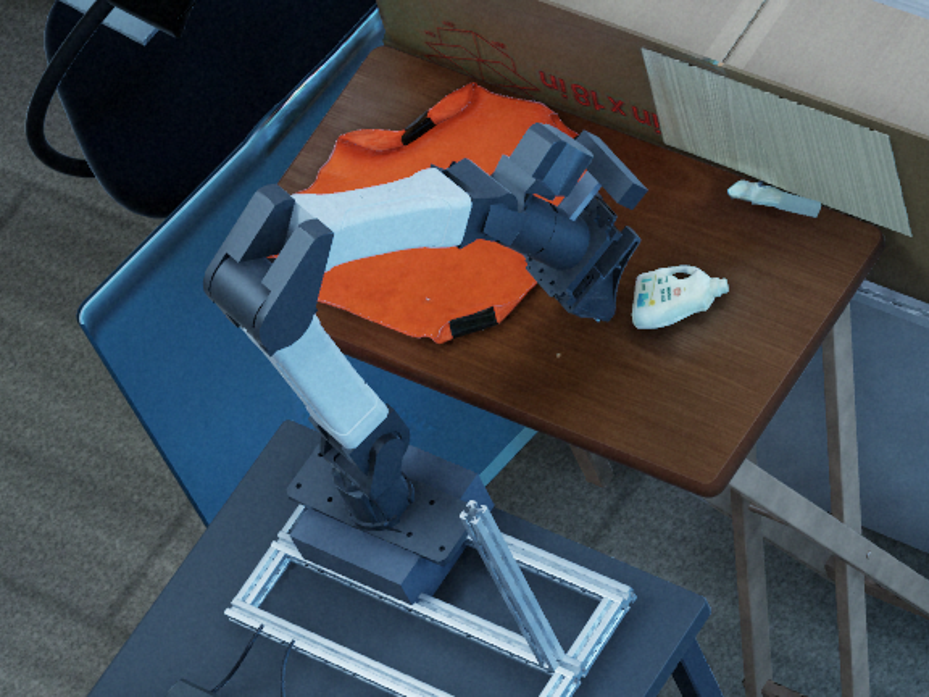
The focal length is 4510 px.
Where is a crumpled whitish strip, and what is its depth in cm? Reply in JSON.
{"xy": [802, 207], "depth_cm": 451.6}
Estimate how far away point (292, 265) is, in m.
4.10
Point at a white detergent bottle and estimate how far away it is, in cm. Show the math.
Pixel: (660, 287)
Edge pixels: (632, 305), (727, 281)
Size in the image = sqrt((727 - 632)**2 + (305 - 281)**2) = 98 px
Physical size ~ 9.7 cm
Distance from the camera = focal length * physical size / size in the image = 4510 * 9.7 / 98 = 446.4 cm
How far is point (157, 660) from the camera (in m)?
4.50
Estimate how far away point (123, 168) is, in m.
5.07
